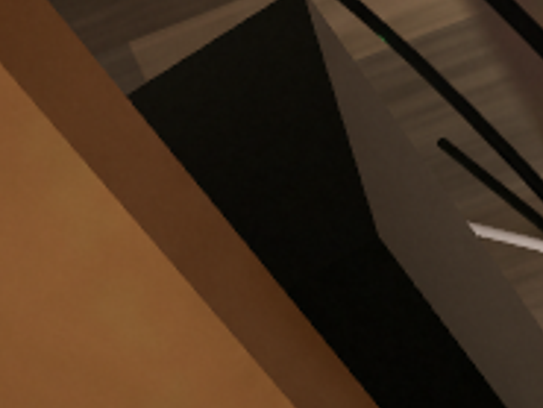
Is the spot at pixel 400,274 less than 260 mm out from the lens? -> Yes.
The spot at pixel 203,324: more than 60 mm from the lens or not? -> Yes.
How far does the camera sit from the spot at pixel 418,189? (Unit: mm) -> 171
